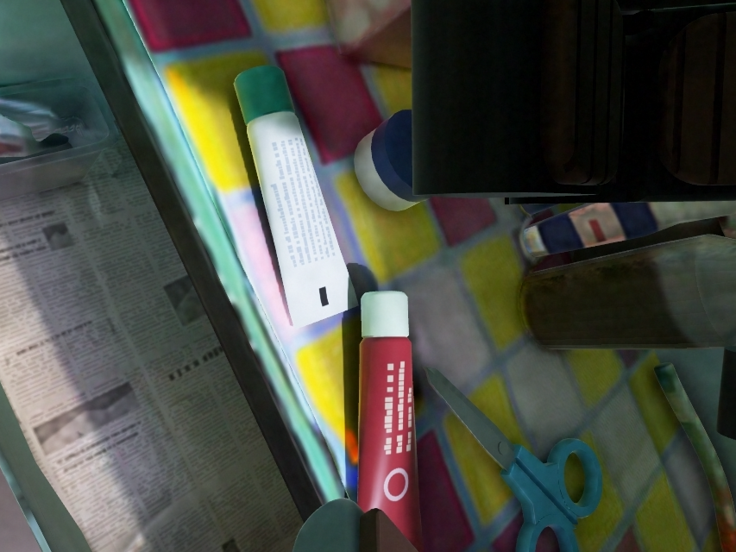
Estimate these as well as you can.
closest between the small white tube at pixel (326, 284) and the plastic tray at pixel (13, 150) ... The small white tube
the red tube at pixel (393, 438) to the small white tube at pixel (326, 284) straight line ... 5.4 cm
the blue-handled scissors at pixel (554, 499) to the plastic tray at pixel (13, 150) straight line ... 40.6 cm
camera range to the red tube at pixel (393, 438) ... 17.9 cm
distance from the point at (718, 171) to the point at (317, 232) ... 13.6 cm
